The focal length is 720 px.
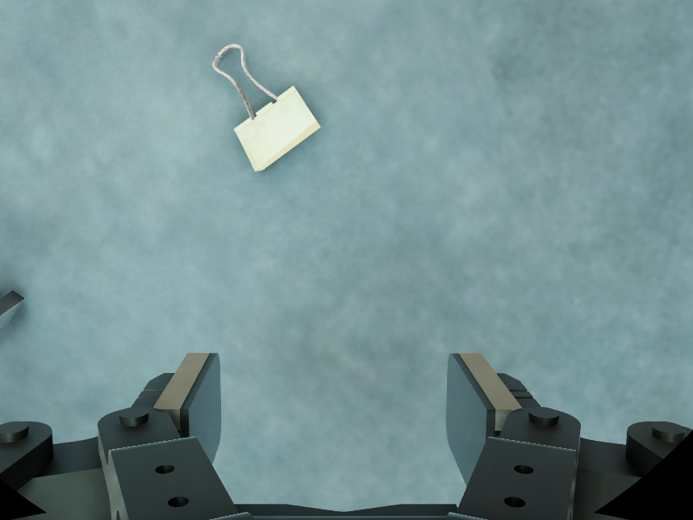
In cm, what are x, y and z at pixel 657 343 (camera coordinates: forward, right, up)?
(35.2, 14.8, -4.0)

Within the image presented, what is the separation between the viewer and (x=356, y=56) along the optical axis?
321mm

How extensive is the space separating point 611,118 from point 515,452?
265mm

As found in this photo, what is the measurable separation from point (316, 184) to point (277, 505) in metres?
0.242

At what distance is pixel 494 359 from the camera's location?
35.0 cm

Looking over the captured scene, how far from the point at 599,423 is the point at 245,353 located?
0.175 meters

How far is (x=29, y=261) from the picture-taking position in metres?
0.333

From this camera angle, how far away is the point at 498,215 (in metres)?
0.337

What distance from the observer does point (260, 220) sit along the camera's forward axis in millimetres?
333

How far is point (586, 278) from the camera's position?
34.4 centimetres

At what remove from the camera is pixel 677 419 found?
360 millimetres

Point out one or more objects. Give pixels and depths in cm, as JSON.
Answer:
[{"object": "yellow binder clip", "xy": [265, 132], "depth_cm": 31.8}]

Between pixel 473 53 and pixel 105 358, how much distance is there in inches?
8.74

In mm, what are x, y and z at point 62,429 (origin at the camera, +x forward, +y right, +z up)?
(349, -138, -83)

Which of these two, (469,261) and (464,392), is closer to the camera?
(464,392)

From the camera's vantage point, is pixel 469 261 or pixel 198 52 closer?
pixel 198 52

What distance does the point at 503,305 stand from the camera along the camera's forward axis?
1.133 ft

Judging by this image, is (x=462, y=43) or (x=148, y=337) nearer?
(x=462, y=43)
